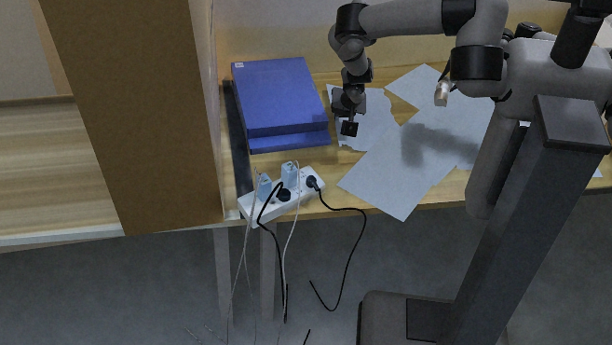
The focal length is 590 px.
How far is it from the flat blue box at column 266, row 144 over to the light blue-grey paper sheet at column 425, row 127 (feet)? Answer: 1.6
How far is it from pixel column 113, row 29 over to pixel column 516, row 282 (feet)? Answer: 3.1
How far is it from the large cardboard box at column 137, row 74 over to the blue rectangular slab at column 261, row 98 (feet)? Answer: 2.1
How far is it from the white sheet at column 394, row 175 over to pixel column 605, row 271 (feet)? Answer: 4.0
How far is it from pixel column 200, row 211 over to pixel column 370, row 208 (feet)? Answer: 1.4
